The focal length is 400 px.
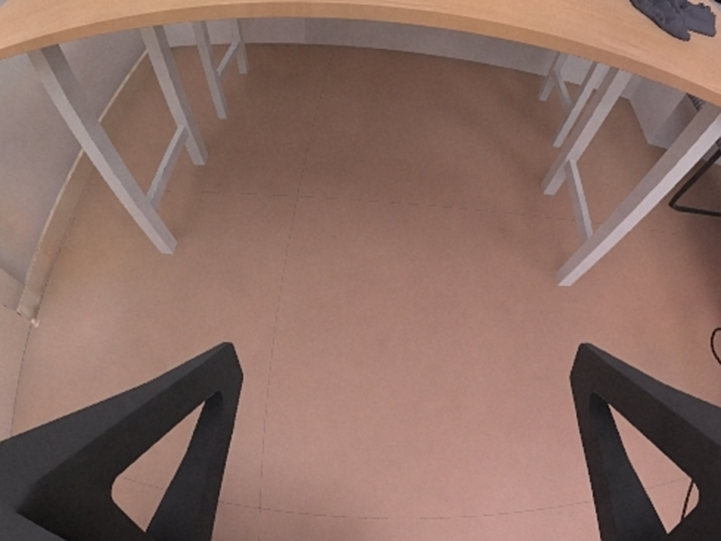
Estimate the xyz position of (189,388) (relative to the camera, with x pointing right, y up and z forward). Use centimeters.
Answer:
(-4.1, -2.8, 8.7)

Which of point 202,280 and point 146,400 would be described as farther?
point 202,280

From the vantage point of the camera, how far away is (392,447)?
2.683ft

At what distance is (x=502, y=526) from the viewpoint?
0.73m

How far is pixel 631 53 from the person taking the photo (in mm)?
260

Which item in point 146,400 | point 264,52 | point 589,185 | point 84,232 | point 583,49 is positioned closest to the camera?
point 146,400

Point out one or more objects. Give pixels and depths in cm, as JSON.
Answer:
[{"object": "grey cloth", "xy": [667, 9], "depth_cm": 29.7}]

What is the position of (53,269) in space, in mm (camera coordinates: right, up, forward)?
(-954, -3, 992)

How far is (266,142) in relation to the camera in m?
1.19

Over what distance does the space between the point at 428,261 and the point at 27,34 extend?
94.6 centimetres

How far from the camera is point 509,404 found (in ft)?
2.80

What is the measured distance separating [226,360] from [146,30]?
93.9cm

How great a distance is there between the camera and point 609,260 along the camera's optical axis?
102.0cm

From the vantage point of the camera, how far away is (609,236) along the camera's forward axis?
74.1 centimetres

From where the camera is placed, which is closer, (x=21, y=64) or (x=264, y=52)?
(x=21, y=64)

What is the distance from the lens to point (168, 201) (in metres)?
1.09

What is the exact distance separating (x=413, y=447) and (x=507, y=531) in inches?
11.85

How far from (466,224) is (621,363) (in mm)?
1019
